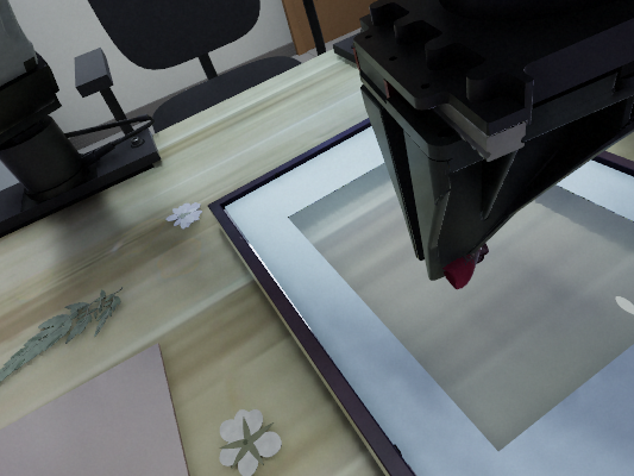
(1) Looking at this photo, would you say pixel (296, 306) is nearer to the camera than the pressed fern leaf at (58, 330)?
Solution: Yes.
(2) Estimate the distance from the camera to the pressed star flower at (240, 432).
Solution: Around 21.5cm.
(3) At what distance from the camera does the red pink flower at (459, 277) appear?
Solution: Around 16.8cm.
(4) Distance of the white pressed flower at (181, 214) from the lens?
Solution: Around 36.7cm.
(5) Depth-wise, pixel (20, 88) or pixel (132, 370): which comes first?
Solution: Pixel (132, 370).
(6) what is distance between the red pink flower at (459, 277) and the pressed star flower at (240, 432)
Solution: Around 13.7cm.
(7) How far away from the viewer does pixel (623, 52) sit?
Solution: Around 8.9cm.
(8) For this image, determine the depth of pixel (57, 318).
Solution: Around 31.2cm.
